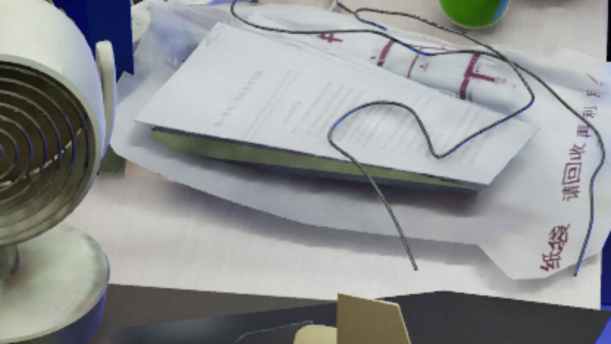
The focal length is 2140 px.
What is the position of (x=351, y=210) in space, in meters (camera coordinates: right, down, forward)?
(0.041, 0.034, 1.883)

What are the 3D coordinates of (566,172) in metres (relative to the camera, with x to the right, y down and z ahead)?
(0.239, 0.001, 1.954)

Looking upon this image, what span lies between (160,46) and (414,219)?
31.4 cm

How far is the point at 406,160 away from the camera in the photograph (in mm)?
1862

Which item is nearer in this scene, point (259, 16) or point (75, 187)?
point (75, 187)

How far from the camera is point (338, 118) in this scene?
1.914m

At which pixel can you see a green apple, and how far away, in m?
[473, 3], 2.160 m

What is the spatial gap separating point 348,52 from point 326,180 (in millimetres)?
156

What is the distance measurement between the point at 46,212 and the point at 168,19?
0.394 metres

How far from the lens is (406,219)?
1871 millimetres

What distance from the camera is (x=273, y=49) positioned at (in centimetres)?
200.4

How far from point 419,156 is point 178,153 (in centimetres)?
22.1

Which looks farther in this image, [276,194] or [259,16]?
[259,16]

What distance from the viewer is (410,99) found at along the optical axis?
1953 millimetres

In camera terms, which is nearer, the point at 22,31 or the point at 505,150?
the point at 22,31

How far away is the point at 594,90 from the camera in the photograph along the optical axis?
2.090 m

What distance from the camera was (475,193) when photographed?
1.901m

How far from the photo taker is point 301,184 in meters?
1.912
